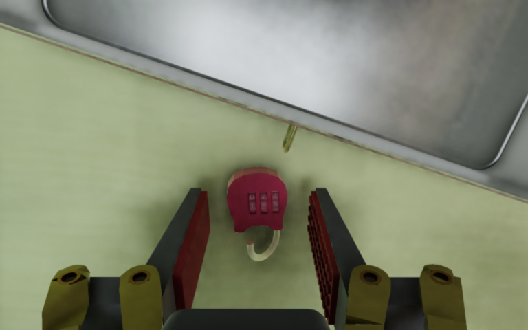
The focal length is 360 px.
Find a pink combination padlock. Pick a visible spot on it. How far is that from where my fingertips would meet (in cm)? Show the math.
Where the fingertips would meet: at (258, 211), depth ≈ 16.6 cm
Pink combination padlock: at (265, 197), depth ≈ 18.0 cm
Ahead = object depth − fingertip depth = 18.0 − 16.6 = 1.4 cm
Right of the fingertips ≈ 0.3 cm
Down from the fingertips ≈ -0.5 cm
Total distance = √(ahead² + right² + down²) = √(1.4² + 0.3² + (-0.5)²) = 1.5 cm
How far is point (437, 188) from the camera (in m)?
0.20
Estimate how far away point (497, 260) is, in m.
0.21
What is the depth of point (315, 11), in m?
0.17
